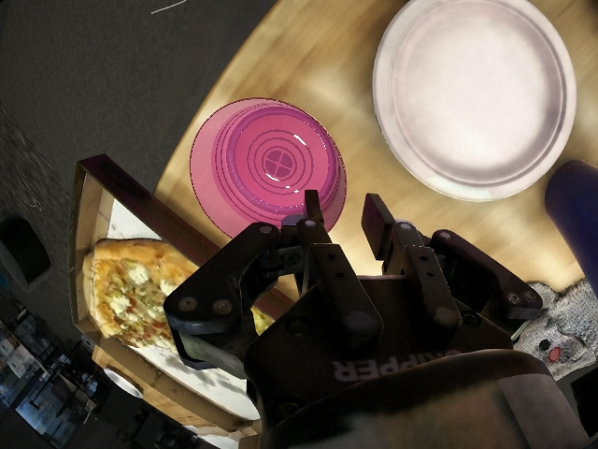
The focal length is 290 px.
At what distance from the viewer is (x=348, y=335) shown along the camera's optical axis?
0.221ft

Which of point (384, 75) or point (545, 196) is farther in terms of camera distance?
point (545, 196)

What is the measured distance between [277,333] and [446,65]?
7.45 inches

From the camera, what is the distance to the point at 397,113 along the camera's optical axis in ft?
0.576

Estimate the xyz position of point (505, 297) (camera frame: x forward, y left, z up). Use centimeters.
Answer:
(8.5, -7.4, -2.6)

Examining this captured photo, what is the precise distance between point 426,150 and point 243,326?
6.80 inches

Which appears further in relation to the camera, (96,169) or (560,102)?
(96,169)

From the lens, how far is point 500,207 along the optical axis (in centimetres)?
20.9

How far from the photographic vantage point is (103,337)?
514 mm

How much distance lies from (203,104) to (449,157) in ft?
0.671

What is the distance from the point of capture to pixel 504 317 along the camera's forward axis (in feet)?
0.280

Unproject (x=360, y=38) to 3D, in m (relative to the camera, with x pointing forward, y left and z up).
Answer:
(0.176, -0.043, 0.131)

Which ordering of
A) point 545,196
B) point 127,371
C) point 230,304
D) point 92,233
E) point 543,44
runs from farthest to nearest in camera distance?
point 127,371 → point 92,233 → point 545,196 → point 543,44 → point 230,304

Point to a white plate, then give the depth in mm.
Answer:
[444,61], 157 mm

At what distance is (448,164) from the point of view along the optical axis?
0.191 meters

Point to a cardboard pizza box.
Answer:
[101,174]

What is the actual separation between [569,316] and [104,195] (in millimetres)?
581

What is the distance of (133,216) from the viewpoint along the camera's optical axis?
312mm

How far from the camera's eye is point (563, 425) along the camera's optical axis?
0.079 ft
